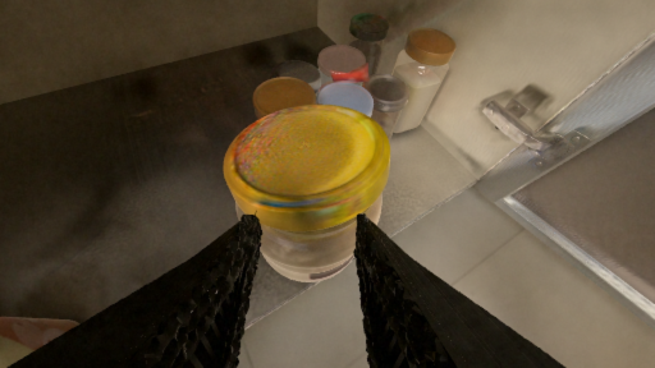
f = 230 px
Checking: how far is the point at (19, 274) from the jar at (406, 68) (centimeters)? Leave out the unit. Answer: 54.2
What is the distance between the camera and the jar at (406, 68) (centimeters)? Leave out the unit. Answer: 32.4
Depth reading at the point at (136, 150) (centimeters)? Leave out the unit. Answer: 36.2
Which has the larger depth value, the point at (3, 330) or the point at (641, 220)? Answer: point at (641, 220)
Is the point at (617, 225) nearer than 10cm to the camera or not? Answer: No.
